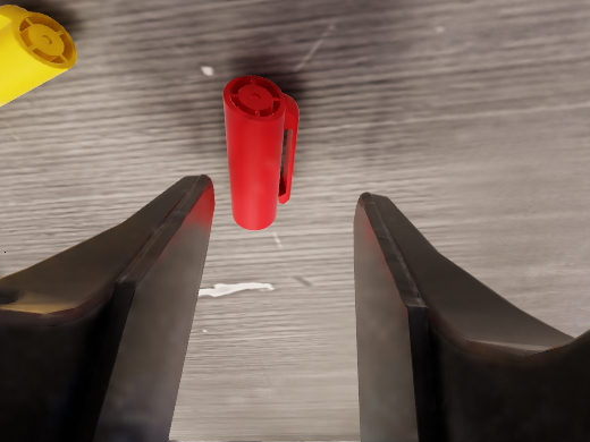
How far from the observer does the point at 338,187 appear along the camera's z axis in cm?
17.0

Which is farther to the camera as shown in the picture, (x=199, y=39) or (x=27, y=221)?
(x=27, y=221)

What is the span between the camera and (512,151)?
0.508 ft

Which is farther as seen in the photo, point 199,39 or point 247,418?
point 247,418

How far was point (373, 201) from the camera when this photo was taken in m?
0.142

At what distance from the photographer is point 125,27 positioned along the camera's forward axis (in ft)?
0.434

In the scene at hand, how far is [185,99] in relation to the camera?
0.483 ft

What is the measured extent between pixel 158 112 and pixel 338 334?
0.380ft

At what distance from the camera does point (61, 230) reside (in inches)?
7.61

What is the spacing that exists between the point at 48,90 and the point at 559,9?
102 mm

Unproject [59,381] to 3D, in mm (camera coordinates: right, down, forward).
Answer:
(-24, 16, 72)

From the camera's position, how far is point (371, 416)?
119mm

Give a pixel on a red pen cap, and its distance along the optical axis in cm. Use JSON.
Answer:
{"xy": [260, 152], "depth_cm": 14.1}

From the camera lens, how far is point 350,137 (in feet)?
0.506

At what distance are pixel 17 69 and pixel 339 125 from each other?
6.5 centimetres

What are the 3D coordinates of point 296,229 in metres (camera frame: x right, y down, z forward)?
(0.000, 0.002, 0.186)

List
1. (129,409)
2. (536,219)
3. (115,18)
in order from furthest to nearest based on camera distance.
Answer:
(536,219) > (115,18) > (129,409)

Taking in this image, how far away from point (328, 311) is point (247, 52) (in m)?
0.110
